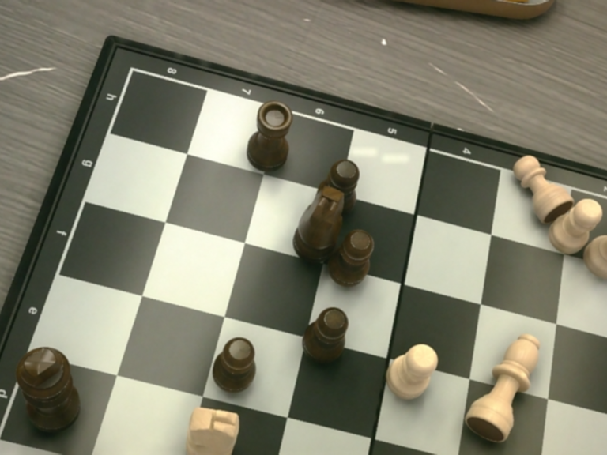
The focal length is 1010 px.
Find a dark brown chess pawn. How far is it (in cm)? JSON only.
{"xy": [323, 330], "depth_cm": 35.6}
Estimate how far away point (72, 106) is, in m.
0.42
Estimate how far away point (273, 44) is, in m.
0.46
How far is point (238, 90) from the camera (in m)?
0.42
